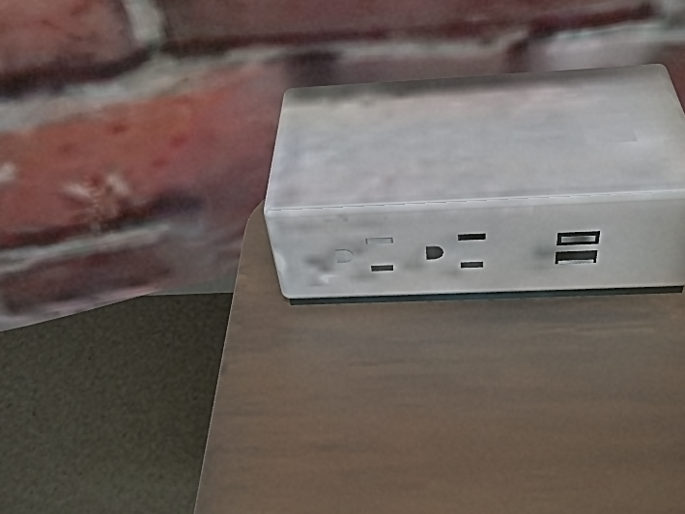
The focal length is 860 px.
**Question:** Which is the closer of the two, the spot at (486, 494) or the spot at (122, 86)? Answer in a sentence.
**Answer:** It's the spot at (486, 494).

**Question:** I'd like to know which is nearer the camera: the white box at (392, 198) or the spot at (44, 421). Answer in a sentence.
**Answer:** It looks like the white box at (392, 198) is nearer.

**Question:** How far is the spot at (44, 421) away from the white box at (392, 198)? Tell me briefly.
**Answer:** Looks like 1.215 metres.

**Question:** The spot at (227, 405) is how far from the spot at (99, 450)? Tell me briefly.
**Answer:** Close to 1.101 metres.

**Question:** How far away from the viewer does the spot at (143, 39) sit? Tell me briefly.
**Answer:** About 0.313 metres.

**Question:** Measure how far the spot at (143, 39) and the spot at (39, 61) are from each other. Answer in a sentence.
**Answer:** I'd say 0.039 metres.

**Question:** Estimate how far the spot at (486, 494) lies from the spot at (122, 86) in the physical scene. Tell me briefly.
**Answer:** About 0.197 metres apart.

